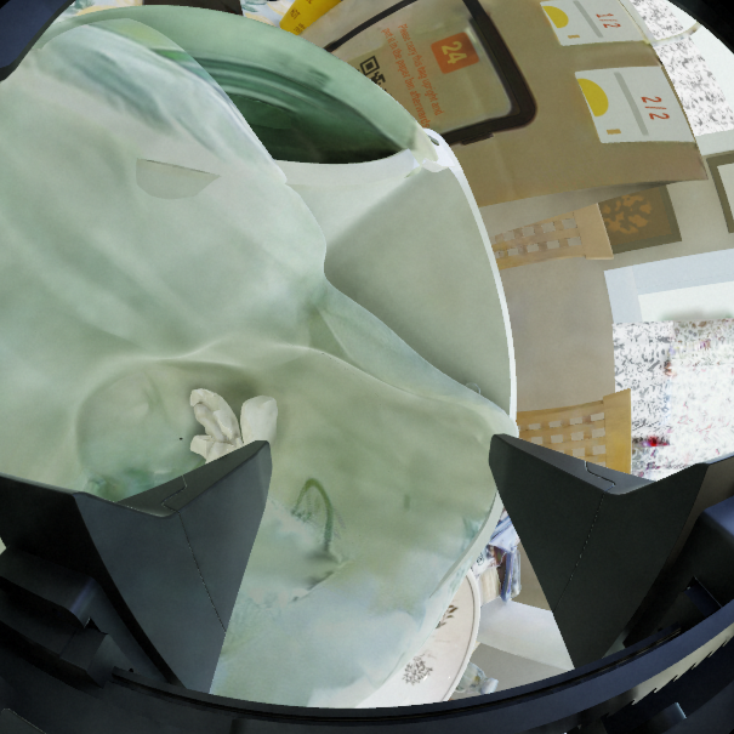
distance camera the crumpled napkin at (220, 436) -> The depth is 24.3 centimetres.
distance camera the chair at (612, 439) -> The depth is 87.2 centimetres.
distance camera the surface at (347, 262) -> The depth is 17.6 centimetres.
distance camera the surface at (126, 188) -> The depth is 6.0 centimetres.
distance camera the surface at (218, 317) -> The depth is 12.5 centimetres.
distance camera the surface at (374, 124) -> The depth is 10.0 centimetres.
